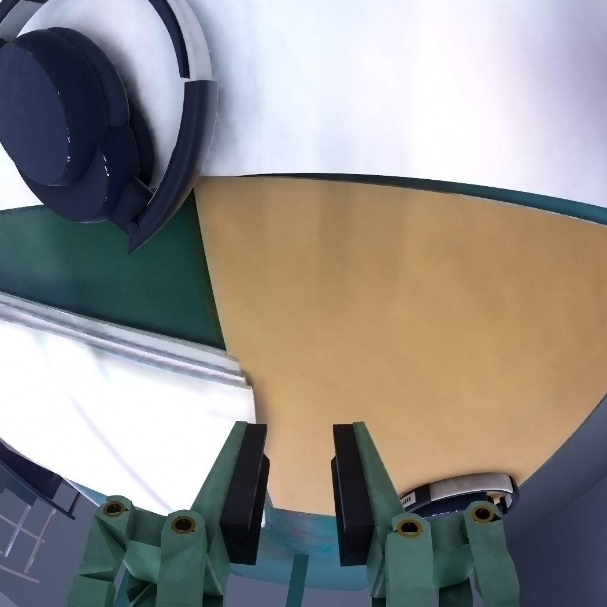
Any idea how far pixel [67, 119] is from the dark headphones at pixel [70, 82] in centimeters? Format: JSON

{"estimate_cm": 1.7}

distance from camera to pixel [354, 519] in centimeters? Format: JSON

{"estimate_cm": 7.2}

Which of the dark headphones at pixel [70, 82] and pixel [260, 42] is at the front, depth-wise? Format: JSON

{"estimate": "dark headphones at pixel [70, 82]"}

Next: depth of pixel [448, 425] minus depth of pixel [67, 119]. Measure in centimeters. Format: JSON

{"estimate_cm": 16.0}

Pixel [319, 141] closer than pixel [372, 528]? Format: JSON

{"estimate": false}

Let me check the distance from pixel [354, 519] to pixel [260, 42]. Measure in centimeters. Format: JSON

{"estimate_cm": 18.1}

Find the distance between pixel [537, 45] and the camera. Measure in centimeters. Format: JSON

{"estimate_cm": 9.0}

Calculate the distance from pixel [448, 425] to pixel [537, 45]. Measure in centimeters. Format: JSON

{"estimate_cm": 28.1}

